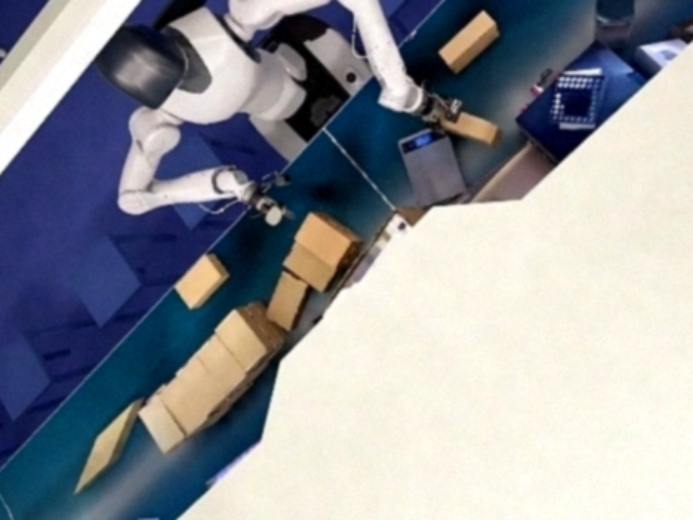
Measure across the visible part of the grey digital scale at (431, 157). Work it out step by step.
Physical span ≈ 24.9 cm
Opposite edges: (420, 132), (444, 199)
Span in the image = √((444 − 420)² + (199 − 132)²) = 71 px
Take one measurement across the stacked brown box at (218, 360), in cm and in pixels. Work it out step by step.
Physical span ≈ 19.5 cm
Opposite edges: (203, 346), (242, 384)
Span in the image = √((242 − 203)² + (384 − 346)²) = 54 px
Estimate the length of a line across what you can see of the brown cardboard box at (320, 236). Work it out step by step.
Physical span ≈ 19.3 cm
Opposite edges: (302, 223), (347, 256)
Span in the image = √((347 − 302)² + (256 − 223)²) = 56 px
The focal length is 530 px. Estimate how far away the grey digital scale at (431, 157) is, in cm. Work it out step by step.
Distance = focal length × physical span / span in the image = 530 × 24.9 / 71 = 185.9 cm
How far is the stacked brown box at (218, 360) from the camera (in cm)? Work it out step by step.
Distance = focal length × physical span / span in the image = 530 × 19.5 / 54 = 191.4 cm
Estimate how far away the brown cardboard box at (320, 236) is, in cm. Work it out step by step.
Distance = focal length × physical span / span in the image = 530 × 19.3 / 56 = 182.7 cm
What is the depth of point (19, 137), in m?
0.758
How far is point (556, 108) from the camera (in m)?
1.555
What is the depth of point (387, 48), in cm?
147.0
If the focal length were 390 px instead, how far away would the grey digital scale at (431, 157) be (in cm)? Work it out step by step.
Distance = focal length × physical span / span in the image = 390 × 24.9 / 71 = 136.8 cm
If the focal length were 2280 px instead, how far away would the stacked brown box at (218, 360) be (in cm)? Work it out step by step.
Distance = focal length × physical span / span in the image = 2280 × 19.5 / 54 = 823.3 cm
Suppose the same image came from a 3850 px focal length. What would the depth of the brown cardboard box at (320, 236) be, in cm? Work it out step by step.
Distance = focal length × physical span / span in the image = 3850 × 19.3 / 56 = 1326.9 cm
